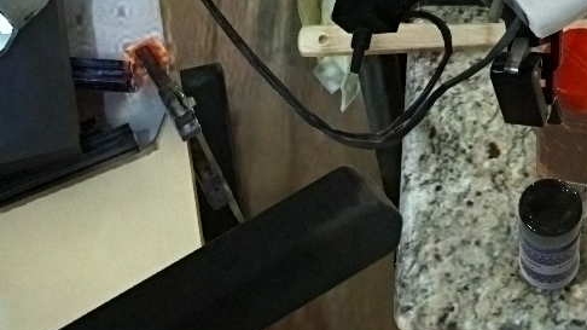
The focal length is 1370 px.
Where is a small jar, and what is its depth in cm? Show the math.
Pixel: (541, 264)
Endpoints: (519, 255), (579, 258)
Size in pixels = √((579 - 519)² + (258 - 255)²) = 60 px
Real size ≈ 4.4 cm
Depth = focal length · real size / size in pixels = 1370 · 4.4 / 60 = 100.5 cm
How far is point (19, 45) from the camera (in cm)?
114.6
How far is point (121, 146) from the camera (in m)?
1.12
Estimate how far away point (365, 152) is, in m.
2.05
